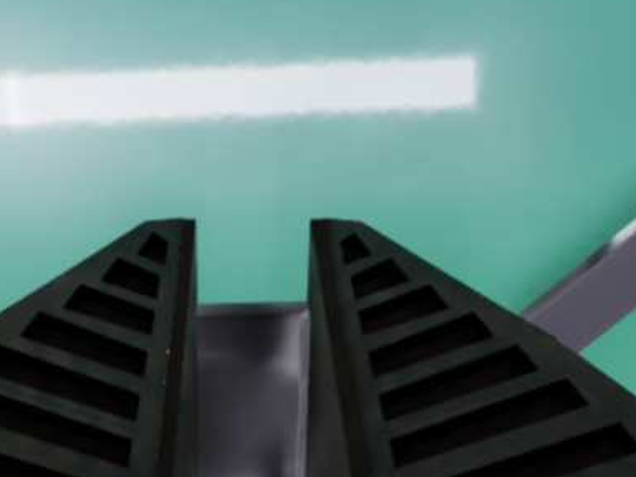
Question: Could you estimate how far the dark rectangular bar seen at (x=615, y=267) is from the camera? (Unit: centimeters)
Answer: Maybe 13.8 cm.

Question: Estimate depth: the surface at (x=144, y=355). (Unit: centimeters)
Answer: Its depth is about 7.7 cm.

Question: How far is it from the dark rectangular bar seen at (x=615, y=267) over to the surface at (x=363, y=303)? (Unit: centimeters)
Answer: approx 6.4 cm

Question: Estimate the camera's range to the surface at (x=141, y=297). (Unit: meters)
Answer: I'd say 0.083 m.

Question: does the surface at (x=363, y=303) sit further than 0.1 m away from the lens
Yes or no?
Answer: No.

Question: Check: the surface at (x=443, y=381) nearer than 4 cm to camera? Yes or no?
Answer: No.

